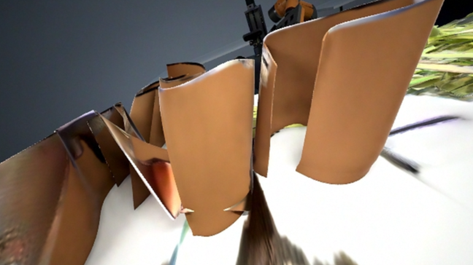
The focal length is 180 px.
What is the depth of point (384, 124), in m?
0.341
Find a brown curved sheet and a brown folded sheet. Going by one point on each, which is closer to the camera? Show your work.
Brown curved sheet: pixel (204, 133), depth ≈ 39.2 cm
Brown folded sheet: pixel (141, 164), depth ≈ 54.1 cm
Depths: 39.2 < 54.1
Closer: brown curved sheet
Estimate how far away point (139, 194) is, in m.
0.613
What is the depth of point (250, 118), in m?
0.515
